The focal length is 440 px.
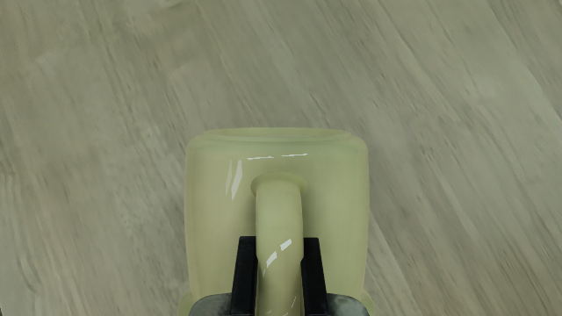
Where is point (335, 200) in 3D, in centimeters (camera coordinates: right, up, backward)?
(2.2, -1.7, -17.8)

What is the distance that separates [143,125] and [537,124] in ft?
0.903

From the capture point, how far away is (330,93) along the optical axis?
0.315 m

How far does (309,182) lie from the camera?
0.565ft

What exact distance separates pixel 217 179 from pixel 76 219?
6.34 inches

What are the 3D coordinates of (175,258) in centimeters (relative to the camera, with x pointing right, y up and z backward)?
(-6.8, -6.5, -28.6)

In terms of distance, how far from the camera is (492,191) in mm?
298

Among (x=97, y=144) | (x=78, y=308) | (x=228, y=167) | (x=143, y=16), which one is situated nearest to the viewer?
(x=228, y=167)

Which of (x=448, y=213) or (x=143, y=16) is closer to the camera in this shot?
(x=448, y=213)

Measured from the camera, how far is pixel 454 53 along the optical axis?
12.76 inches

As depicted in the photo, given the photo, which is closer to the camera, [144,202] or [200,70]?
[144,202]

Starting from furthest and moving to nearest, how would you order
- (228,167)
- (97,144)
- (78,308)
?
(97,144) > (78,308) > (228,167)

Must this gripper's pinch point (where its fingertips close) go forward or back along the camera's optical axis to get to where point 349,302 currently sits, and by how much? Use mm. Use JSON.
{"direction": "back", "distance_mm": 28}

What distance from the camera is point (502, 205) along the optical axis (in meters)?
0.296

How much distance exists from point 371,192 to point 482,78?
0.119 m

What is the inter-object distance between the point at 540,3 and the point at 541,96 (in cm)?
7.5

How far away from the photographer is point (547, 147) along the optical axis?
30.6 cm

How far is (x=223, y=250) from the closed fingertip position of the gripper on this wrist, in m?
0.031

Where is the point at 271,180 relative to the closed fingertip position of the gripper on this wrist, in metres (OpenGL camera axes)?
(-0.003, 0.027, -0.006)

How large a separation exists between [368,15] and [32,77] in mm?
248

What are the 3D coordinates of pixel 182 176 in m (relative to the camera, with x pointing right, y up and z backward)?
(-0.067, -0.013, -0.299)

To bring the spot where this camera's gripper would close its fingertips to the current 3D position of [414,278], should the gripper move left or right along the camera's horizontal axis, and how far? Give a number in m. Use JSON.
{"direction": "right", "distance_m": 0.086}

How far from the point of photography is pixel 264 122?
0.310 m

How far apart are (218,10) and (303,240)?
23.8 cm

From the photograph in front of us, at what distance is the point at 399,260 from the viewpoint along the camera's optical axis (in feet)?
0.940

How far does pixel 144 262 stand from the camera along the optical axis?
28.5cm

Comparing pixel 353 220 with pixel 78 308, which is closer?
pixel 353 220
